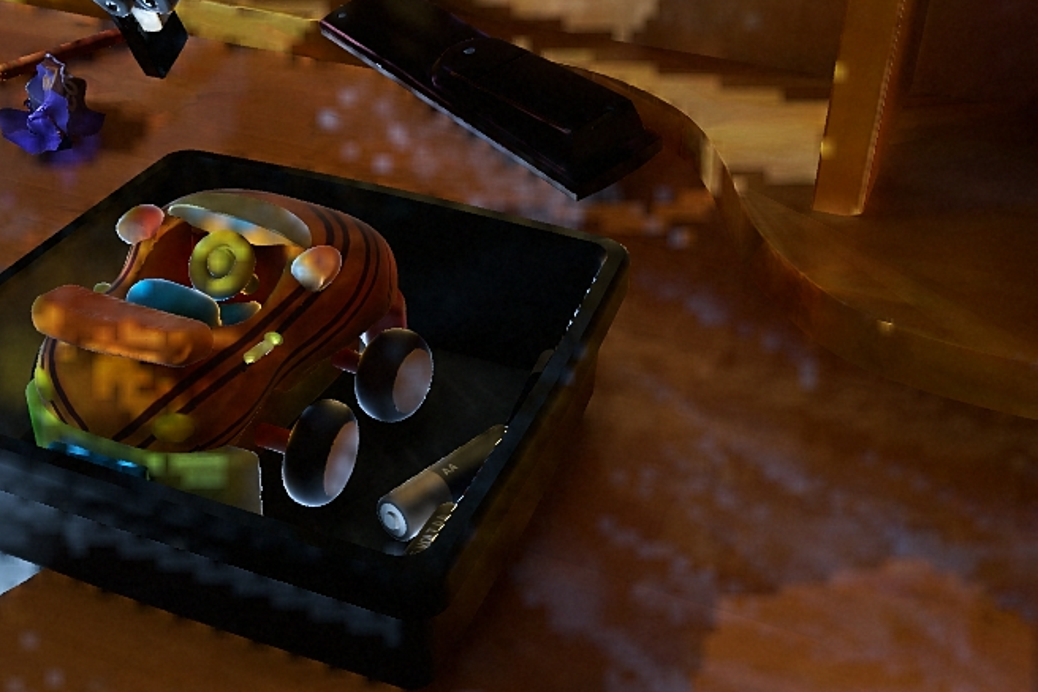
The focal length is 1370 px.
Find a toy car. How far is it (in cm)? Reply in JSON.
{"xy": [277, 311], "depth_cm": 37.8}
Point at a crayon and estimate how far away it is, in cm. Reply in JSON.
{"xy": [87, 41], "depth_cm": 70.2}
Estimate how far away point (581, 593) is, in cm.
37.5
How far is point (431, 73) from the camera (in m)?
0.632
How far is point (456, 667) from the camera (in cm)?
35.0
